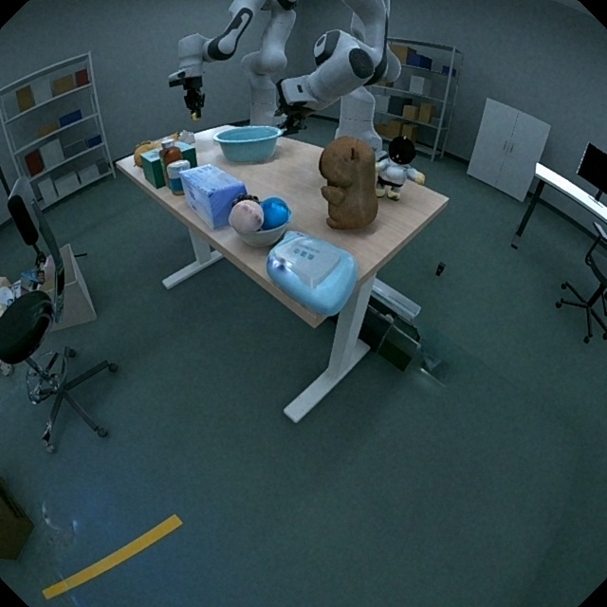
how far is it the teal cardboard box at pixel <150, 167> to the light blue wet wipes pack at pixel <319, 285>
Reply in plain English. Straight-line distance, the teal cardboard box at pixel <150, 167> to the light blue wet wipes pack at pixel <319, 285>: 26.8 inches.
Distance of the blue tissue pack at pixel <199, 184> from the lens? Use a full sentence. The distance between the camera and the blue tissue pack at pixel <199, 184> comes out to 21.1 inches.
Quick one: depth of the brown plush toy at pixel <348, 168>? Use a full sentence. The z-distance from the camera to the brown plush toy at pixel <348, 168> is 18.5 inches.
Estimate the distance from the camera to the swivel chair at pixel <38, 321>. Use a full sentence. The swivel chair at pixel <38, 321> has a depth from the camera of 25.1 inches.
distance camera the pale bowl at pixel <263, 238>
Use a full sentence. The pale bowl at pixel <263, 238> sits 19.5 inches from the camera.
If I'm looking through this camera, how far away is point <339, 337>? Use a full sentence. From the viewpoint of this photo, point <339, 337> is 38.3 inches away.
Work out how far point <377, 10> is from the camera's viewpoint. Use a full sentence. The distance from the camera to point <377, 10> is 15.5 inches.
